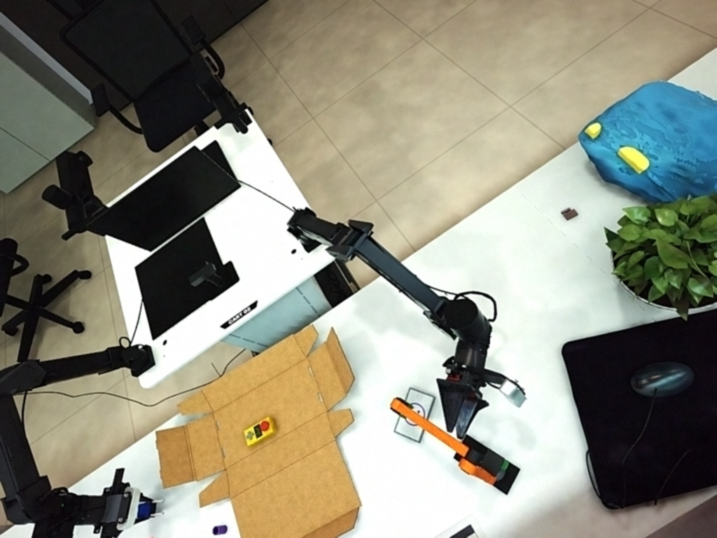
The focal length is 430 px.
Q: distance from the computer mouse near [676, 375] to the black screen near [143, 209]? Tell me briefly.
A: Straight line: 133.2 centimeters.
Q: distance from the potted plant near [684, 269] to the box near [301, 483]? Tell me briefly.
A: Straight line: 83.2 centimeters.
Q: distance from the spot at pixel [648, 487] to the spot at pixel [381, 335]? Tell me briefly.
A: Straight line: 56.8 centimeters.
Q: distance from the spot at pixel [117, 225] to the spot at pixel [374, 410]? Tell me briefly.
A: Straight line: 90.7 centimeters.
